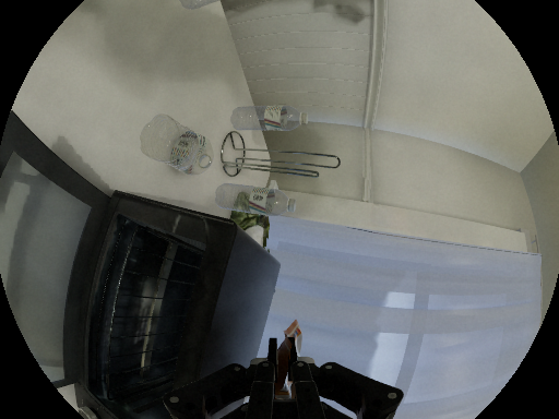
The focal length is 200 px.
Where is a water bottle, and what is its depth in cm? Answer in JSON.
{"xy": [229, 198], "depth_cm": 44.1}
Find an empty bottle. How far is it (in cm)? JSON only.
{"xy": [163, 146], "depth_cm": 20.4}
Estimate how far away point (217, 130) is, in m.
0.423
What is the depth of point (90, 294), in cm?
13.7
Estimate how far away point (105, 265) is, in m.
0.169
